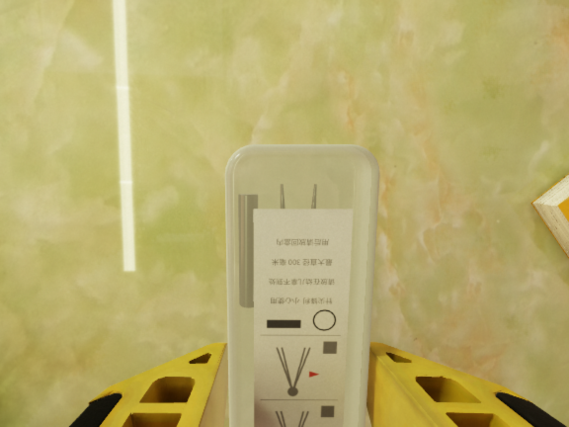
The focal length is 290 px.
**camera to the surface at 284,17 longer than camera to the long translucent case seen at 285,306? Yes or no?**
yes

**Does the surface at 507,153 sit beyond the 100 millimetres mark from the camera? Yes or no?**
yes

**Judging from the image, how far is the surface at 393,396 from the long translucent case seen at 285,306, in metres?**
Close to 0.034 metres.

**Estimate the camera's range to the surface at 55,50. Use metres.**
Looks like 0.144 metres.

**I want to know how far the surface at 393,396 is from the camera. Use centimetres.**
It's about 7.5 centimetres away.

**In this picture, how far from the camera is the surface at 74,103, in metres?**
Roughly 0.149 metres.

